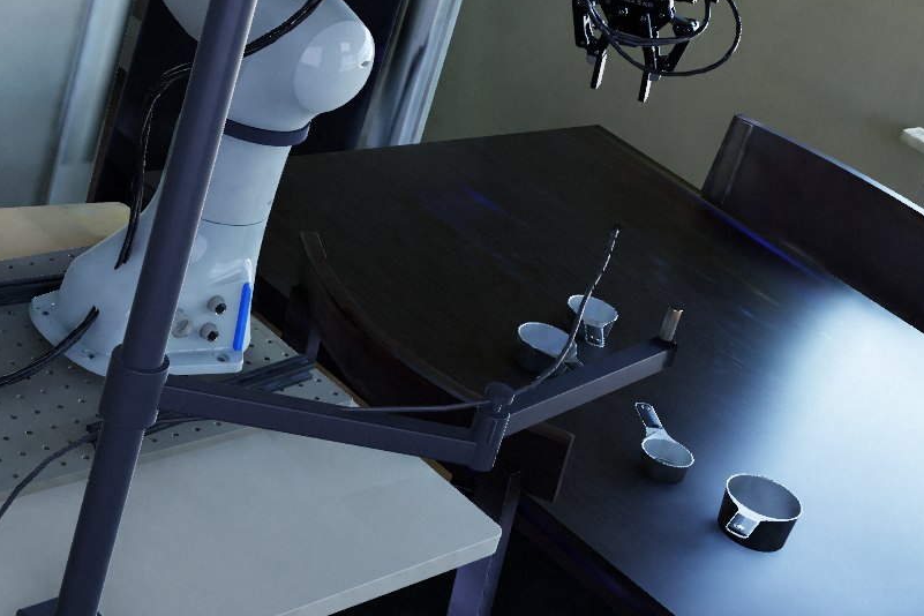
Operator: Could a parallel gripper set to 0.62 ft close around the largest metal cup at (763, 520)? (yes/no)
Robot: yes
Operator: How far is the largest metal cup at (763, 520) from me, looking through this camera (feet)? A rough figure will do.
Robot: around 8 ft
